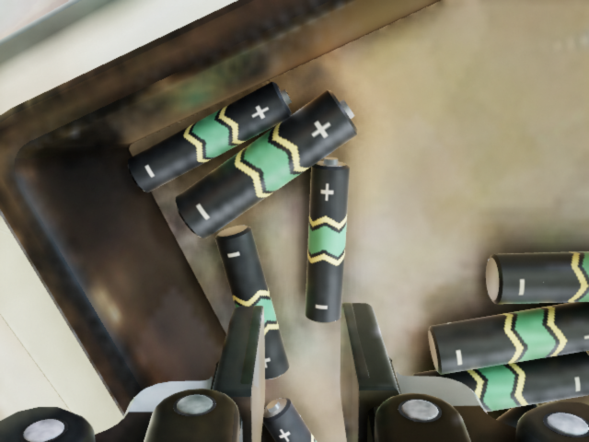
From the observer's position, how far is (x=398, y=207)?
0.168m

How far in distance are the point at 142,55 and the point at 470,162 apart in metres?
0.089

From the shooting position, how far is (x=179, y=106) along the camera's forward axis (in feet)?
0.473

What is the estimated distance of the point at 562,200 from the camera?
0.167 meters

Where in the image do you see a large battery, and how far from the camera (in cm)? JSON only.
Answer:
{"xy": [232, 200], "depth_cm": 15.4}

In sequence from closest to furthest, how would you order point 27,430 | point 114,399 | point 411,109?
point 27,430
point 114,399
point 411,109

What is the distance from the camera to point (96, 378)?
207mm

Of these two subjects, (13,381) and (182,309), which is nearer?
(182,309)

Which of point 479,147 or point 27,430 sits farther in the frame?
point 479,147

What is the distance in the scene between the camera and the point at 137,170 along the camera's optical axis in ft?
0.508

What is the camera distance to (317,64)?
15.7cm

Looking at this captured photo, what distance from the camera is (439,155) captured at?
0.538 feet

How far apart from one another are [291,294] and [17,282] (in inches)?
3.48

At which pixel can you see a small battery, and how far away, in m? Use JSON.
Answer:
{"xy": [321, 224], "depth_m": 0.159}

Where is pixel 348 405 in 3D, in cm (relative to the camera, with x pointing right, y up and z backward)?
(1.0, -3.3, -11.4)

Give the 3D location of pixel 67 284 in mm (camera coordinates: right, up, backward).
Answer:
(-47, -13, -131)

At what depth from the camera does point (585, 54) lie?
0.157m

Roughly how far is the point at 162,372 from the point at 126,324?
0.015m

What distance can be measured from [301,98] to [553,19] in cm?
6.5
